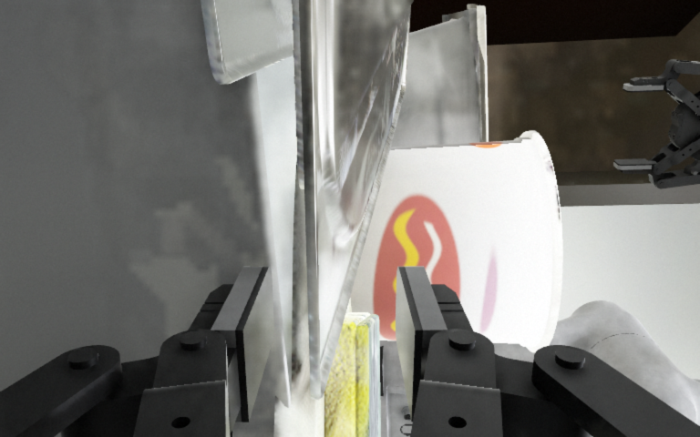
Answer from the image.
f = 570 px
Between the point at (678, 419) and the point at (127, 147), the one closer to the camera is the point at (678, 419).
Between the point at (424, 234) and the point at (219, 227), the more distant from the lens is the point at (424, 234).
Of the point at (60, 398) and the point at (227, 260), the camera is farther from the point at (227, 260).
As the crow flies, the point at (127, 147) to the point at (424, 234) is 20.4 cm.
